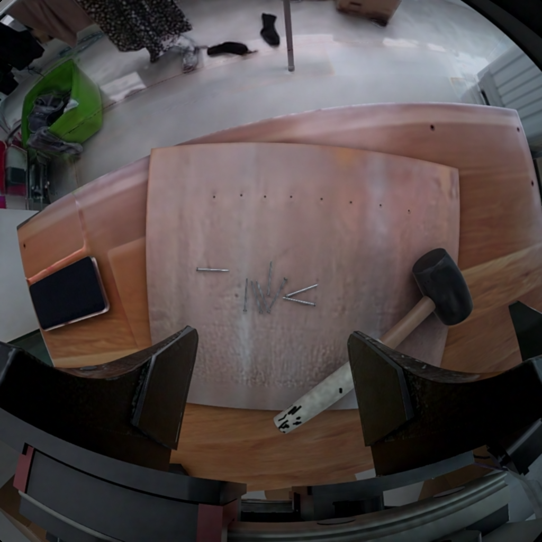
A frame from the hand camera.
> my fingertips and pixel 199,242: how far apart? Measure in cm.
roughly 17.9 cm
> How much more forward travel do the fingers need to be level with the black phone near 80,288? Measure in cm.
Looks like 11.6 cm.
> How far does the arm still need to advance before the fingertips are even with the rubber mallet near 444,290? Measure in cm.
Around 7.9 cm forward.
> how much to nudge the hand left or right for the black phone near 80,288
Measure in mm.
263 mm to the left, approximately.
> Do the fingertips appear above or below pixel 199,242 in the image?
The fingertips appear below pixel 199,242 in the image.
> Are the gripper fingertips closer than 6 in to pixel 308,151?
No.
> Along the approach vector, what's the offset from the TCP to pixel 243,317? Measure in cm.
Estimated 9.8 cm.
